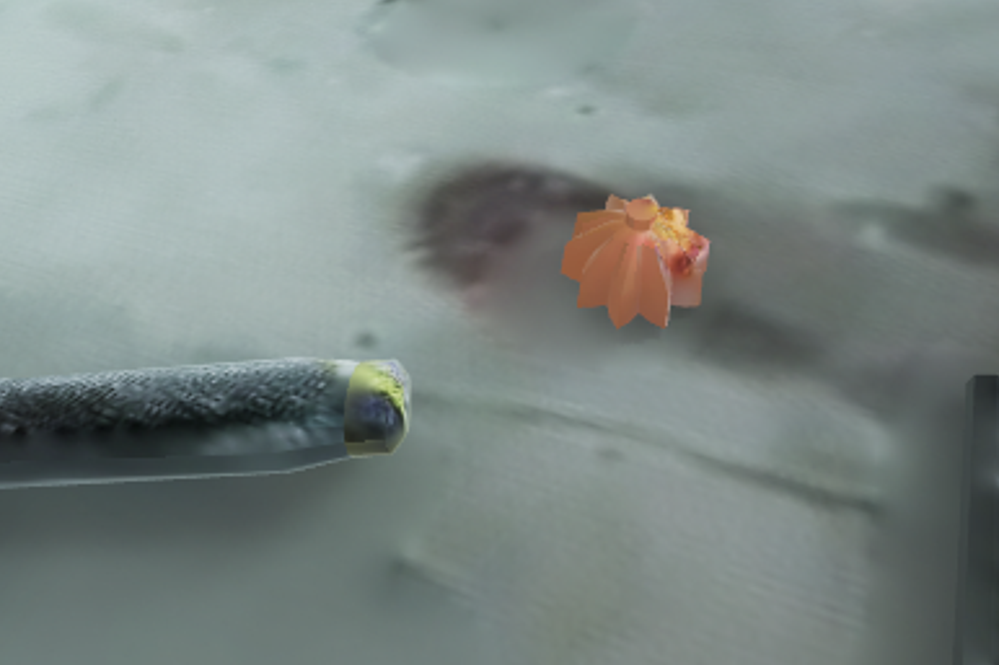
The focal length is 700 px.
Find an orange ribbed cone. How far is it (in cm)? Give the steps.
Position in the image: (650, 252)
Edges: (561, 261), (705, 261)
Apparent span = 705 − 561 = 144 px
Real span ≈ 2.9 cm
Depth = focal length × real span / apparent span = 700 × 2.9 / 144 = 14.1 cm
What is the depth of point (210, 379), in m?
0.119
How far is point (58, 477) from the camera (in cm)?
11.5
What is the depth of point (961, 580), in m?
0.100
